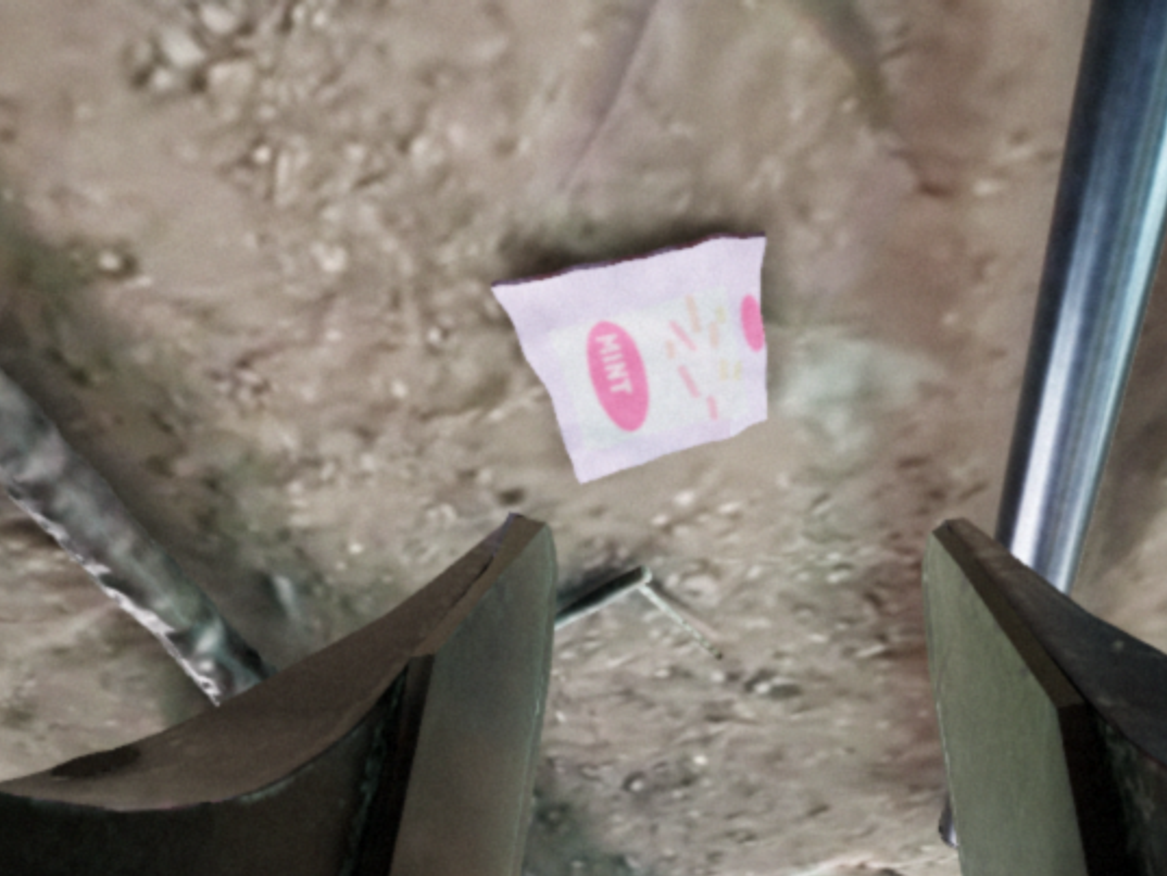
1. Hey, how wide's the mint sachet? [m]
approx. 0.046 m
